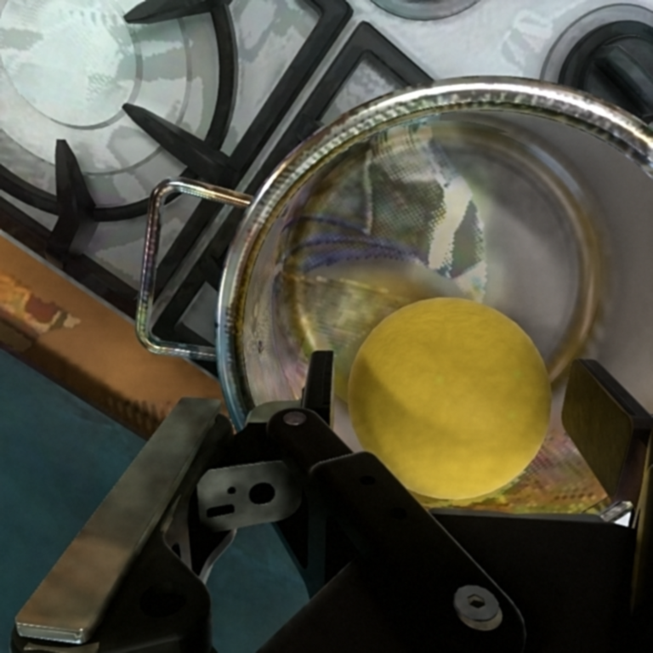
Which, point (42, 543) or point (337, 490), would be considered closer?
point (337, 490)

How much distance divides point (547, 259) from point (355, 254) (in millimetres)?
66

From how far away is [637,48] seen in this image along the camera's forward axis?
0.585 ft

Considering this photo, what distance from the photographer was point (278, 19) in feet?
0.624

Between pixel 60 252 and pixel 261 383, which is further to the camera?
pixel 60 252

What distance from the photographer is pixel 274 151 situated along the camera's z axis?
0.197 m

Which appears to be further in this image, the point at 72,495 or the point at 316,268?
the point at 316,268

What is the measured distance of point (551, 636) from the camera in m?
0.073

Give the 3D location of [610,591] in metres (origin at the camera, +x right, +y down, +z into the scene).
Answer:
(0.040, 0.038, 0.080)

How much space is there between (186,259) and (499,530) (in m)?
0.162

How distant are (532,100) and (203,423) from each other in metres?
0.096

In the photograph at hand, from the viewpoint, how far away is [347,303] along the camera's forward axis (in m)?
0.203

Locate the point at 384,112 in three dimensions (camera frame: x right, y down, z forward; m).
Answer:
(0.013, -0.046, 0.122)

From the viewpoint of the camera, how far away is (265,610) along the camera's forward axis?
0.183 m

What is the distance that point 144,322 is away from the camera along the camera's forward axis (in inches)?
5.82

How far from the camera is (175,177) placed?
0.137 meters

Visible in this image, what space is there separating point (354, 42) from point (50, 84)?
0.343 feet
